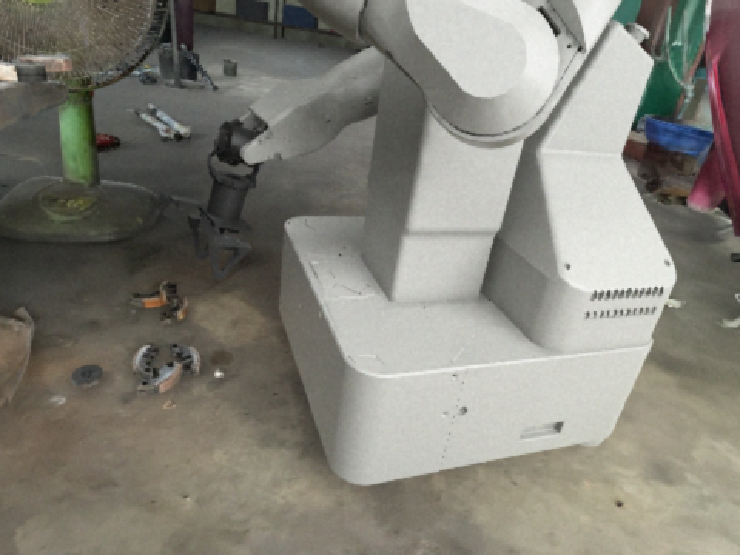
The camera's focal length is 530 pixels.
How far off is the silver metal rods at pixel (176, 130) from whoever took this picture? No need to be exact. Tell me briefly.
It's roughly 2.2 m from the lens.
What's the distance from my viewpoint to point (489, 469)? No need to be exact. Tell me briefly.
Approximately 0.8 m.
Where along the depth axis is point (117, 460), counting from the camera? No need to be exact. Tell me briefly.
Looks like 0.8 m.
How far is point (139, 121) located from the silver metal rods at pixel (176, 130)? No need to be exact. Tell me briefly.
Approximately 0.3 m.
